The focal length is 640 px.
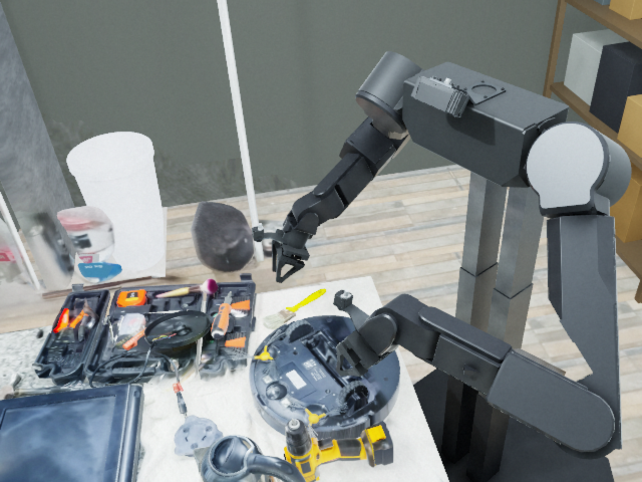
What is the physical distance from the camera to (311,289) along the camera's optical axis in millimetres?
1714

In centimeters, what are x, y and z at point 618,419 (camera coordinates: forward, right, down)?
(86.2, 40.1, 24.0)

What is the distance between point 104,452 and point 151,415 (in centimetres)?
15.0

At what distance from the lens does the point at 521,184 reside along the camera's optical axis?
102.7cm

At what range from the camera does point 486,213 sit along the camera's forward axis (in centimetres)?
129.8

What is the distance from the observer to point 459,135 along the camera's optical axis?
1.064 metres

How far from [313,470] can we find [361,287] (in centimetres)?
58.7

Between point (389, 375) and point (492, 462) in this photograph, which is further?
point (492, 462)

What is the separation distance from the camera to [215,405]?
1.427m

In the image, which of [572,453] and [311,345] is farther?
[311,345]

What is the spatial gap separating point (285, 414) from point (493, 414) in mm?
549

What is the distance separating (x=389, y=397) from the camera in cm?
134.5

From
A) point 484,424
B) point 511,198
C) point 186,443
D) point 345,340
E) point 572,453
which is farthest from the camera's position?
point 484,424

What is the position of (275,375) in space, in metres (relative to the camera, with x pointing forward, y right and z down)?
(1.402, -0.100, 0.294)

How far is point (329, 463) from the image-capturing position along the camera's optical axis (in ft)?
4.244

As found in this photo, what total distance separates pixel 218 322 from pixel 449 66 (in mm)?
800

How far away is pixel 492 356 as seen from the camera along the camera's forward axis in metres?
0.950
